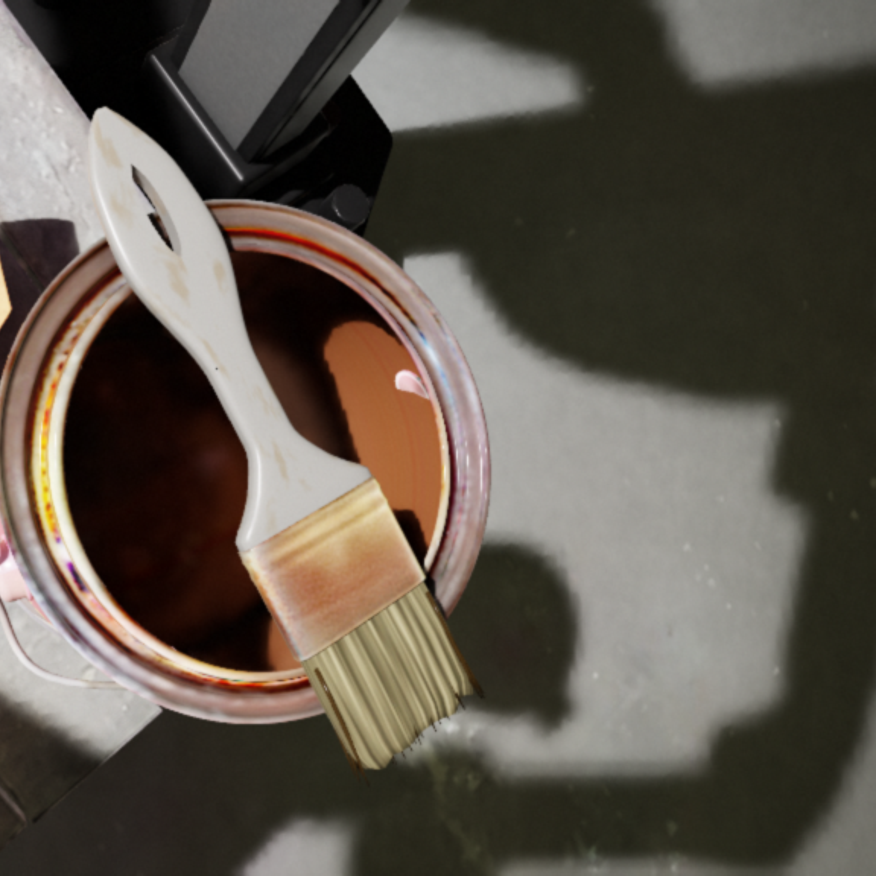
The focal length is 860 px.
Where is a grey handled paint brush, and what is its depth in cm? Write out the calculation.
Pixel: (307, 520)
Edge pixels: (95, 112), (423, 737)
Span in pixels = sqrt((423 - 95)^2 + (737 - 112)^2) = 706 px
Actual span: about 22.3 cm
Depth = focal length * actual span / span in pixels = 860 * 22.3 / 706 = 27.2 cm
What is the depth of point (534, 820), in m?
1.455
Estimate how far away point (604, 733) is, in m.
1.533
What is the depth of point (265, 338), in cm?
41.9
